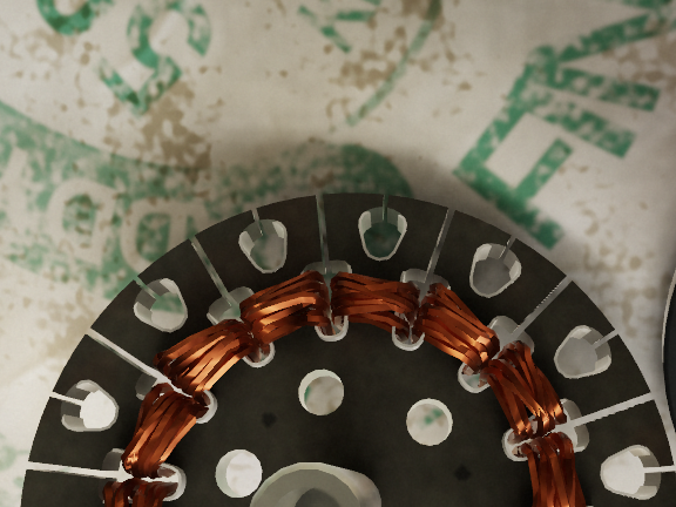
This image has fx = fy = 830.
farther one between the dark wound stator at column 378, row 438 and the surface at column 324, row 495 ... the dark wound stator at column 378, row 438
the surface at column 434, row 384 distance from lens ... 16 cm
sensor-to-surface at column 320, row 369 distance ... 16 cm
point-to-point distance the surface at column 623, row 437–the dark wound stator at column 378, row 438 ... 5 cm
